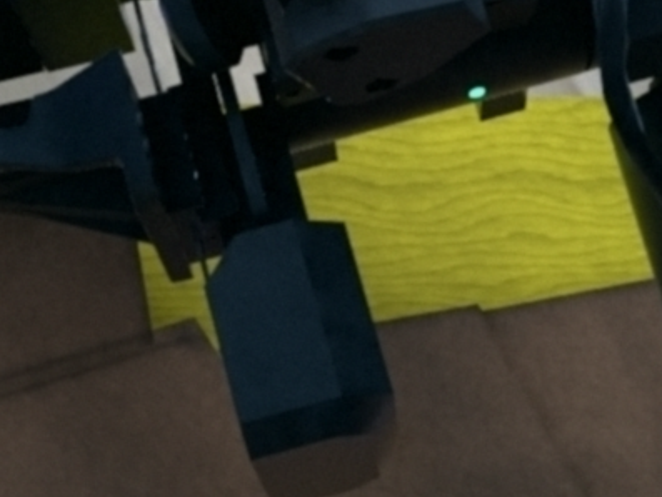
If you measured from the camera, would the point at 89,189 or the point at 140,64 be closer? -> The point at 89,189.
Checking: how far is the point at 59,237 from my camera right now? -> 420 millimeters.
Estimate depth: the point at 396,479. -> It's about 436 millimeters away.
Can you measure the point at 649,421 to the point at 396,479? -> It comes to 80 millimeters.
